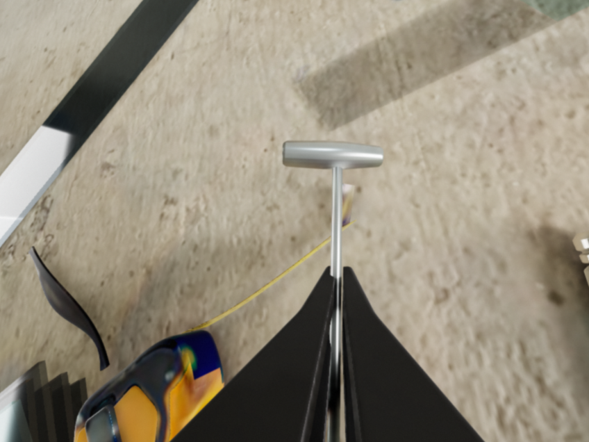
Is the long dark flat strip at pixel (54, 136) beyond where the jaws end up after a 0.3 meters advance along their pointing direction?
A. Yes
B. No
B. No
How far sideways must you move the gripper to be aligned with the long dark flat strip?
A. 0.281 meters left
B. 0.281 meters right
A. 0.281 meters left
